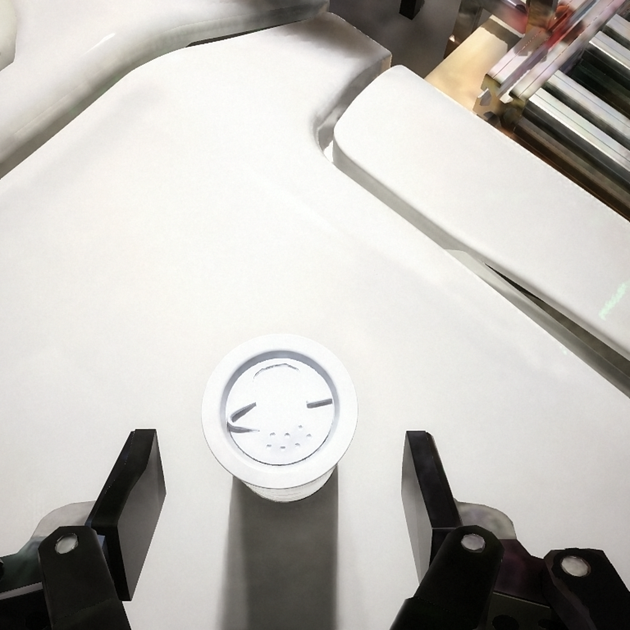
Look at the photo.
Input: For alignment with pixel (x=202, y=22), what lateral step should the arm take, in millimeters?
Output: My estimate is 52 millimeters left.
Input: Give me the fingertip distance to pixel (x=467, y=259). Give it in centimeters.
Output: 19.2 centimeters in a straight line.
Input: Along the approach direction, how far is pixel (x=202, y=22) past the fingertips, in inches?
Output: Close to 9.1 inches.
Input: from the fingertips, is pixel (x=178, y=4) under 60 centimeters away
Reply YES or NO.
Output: YES
